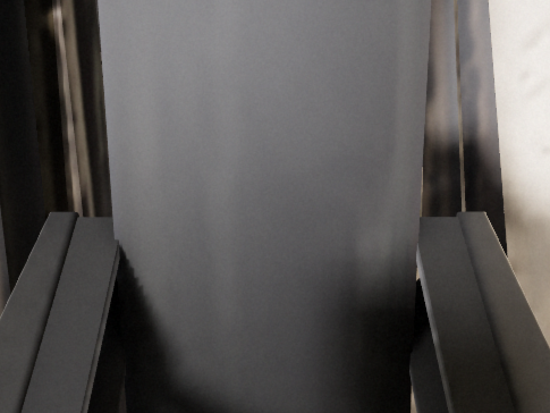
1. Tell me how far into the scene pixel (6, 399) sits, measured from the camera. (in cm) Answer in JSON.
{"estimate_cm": 10.2}
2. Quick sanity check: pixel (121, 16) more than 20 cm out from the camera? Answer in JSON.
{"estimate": false}
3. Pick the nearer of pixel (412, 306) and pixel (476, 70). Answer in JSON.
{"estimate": "pixel (412, 306)"}
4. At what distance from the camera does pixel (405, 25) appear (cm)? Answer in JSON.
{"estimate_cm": 11.8}
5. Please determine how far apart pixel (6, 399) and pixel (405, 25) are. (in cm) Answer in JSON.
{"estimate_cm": 7.5}
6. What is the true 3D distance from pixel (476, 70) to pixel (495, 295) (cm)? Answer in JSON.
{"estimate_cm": 12.2}
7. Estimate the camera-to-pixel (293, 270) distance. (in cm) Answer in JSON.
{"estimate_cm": 12.9}
